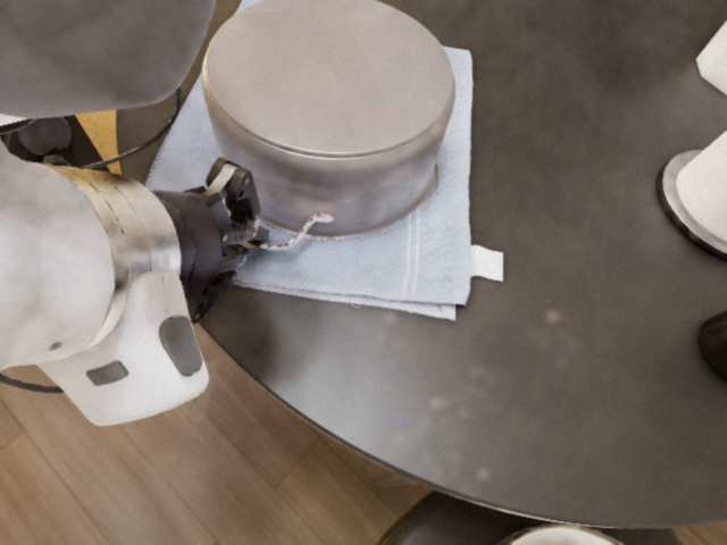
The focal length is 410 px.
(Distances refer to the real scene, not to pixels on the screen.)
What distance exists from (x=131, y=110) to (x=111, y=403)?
399 mm

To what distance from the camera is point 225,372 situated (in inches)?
42.53

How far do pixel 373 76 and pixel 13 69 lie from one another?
328 mm

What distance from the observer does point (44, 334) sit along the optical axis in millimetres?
155

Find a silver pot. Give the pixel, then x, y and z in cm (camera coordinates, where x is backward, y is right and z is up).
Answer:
[362,74], at (-37.7, -0.1, 18.1)

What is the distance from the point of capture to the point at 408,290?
15.67 inches

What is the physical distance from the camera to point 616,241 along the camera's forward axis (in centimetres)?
46.1

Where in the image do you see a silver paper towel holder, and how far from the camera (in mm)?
(679, 219), 469 mm

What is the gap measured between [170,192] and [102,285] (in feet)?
0.345

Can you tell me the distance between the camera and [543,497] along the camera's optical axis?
1.085 ft

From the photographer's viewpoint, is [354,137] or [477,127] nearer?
[354,137]

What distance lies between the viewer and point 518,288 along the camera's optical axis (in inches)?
16.51

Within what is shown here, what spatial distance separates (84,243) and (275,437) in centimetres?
96.3

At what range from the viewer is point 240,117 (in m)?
0.338

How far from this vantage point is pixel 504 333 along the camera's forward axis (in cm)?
39.5

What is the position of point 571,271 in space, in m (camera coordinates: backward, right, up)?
(-0.435, 0.220, 0.001)

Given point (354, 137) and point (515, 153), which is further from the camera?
point (515, 153)

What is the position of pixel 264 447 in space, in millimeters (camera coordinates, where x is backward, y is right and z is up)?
(-1007, -242, -428)

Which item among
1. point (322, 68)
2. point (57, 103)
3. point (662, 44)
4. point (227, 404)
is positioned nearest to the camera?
point (57, 103)
